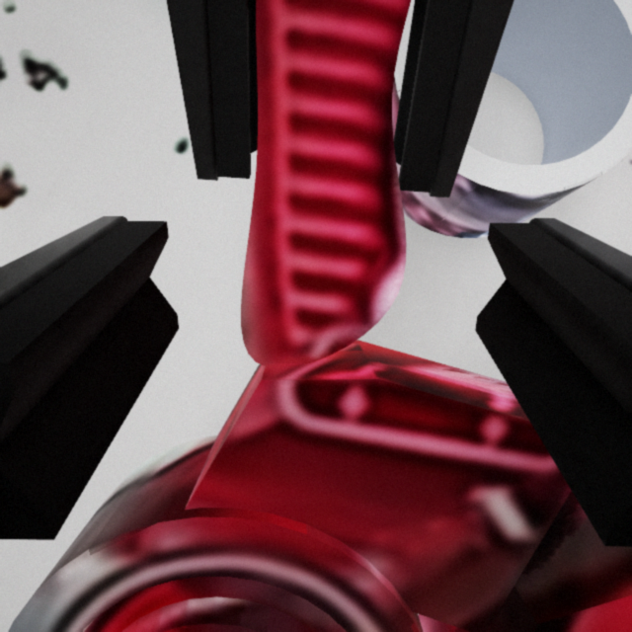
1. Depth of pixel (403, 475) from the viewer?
It's roughly 11.7cm from the lens.
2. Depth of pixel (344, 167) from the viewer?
It's roughly 12.2cm from the lens.
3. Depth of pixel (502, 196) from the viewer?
It's roughly 19.2cm from the lens.
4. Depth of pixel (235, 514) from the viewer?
It's roughly 11.4cm from the lens.
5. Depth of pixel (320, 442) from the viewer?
It's roughly 11.6cm from the lens.
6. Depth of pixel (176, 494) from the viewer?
It's roughly 12.5cm from the lens.
